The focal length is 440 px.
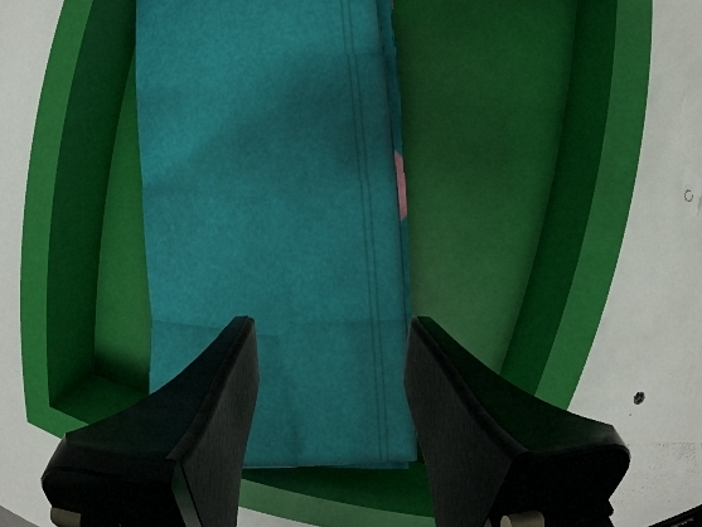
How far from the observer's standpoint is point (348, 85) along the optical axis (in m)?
0.211

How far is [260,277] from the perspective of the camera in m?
0.229

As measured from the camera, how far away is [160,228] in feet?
0.744

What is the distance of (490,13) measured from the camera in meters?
0.214

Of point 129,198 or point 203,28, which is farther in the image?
point 129,198

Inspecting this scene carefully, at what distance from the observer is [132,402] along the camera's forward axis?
250mm

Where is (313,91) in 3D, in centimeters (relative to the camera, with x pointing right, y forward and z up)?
(-1.9, 21.3, 8.8)

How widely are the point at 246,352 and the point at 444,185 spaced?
16.2 cm

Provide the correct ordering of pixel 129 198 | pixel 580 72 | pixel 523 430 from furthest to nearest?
pixel 129 198 → pixel 580 72 → pixel 523 430

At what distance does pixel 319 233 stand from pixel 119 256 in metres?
0.131

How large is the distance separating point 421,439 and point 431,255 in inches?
5.64

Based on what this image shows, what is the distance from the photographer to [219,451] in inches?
3.03

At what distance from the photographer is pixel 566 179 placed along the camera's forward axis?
211 millimetres

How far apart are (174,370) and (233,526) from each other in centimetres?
15.4

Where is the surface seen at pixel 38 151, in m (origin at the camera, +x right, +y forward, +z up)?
(-0.164, 0.186, 0.058)

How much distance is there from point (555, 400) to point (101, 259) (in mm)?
275

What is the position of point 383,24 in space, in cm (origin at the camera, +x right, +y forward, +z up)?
(1.9, 20.8, 12.5)

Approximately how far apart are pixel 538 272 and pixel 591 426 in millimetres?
177

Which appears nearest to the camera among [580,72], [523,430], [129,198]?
[523,430]

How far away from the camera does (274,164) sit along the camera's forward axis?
222mm

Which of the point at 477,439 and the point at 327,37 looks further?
the point at 327,37

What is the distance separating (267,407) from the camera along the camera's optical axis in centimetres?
22.0

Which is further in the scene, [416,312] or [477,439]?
[416,312]
